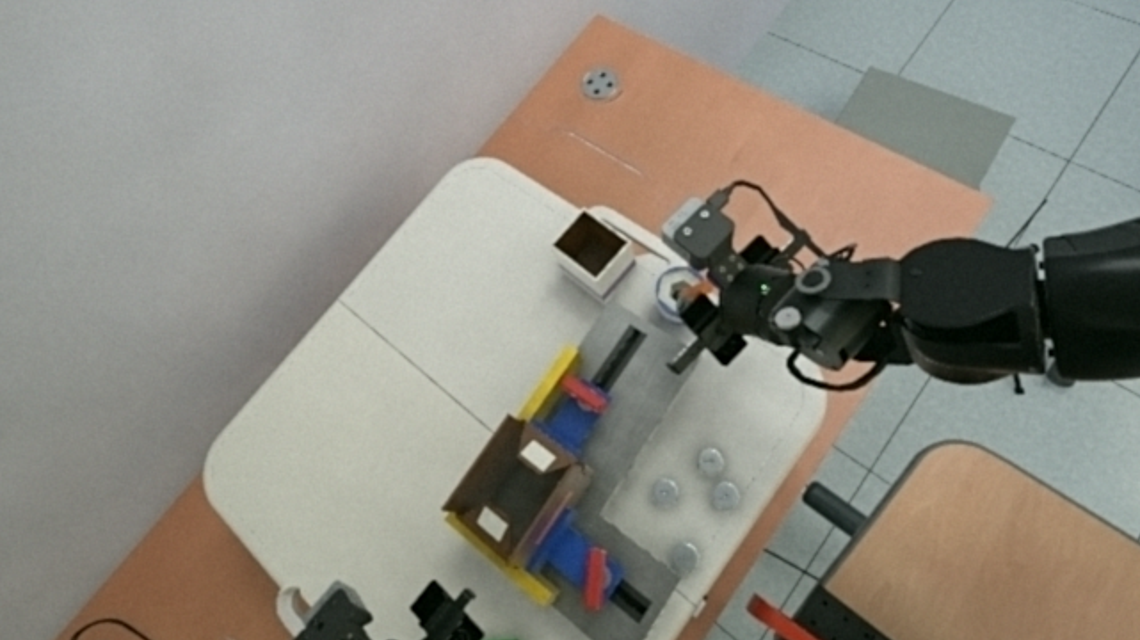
Edge to edge, the box at pixel (530, 440) spans 0.09 m.
The depth of the box at pixel (530, 440) is 0.57 m.
